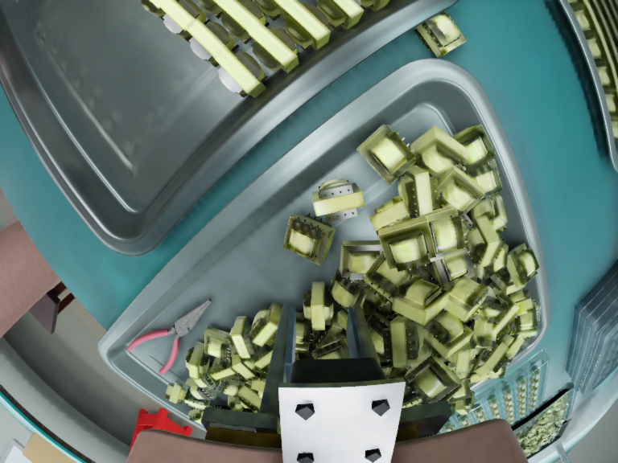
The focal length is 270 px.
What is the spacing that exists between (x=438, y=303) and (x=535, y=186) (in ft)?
0.434

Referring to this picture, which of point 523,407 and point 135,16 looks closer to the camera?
point 135,16

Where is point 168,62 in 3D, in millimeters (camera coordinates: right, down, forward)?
(-82, -99, 120)

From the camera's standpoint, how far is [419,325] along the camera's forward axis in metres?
0.128

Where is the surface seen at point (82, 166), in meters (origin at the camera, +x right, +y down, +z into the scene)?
(-0.159, -0.045, 0.137)

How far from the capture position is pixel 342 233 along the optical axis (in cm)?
16.2

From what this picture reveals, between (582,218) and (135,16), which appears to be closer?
(135,16)

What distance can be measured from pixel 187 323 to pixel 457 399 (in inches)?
9.00

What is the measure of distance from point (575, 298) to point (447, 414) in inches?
11.69

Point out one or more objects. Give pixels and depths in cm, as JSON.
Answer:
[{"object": "loose component", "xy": [317, 301], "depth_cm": 15.6}]

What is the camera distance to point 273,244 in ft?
0.547

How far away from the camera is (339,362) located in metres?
0.064

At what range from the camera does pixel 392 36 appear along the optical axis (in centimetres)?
10.1

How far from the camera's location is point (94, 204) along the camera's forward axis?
13.9cm

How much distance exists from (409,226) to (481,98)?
0.083m

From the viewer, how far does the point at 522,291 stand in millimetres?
151

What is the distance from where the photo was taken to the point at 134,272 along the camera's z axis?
0.584ft

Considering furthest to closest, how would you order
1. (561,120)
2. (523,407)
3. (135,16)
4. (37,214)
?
1. (523,407)
2. (37,214)
3. (561,120)
4. (135,16)
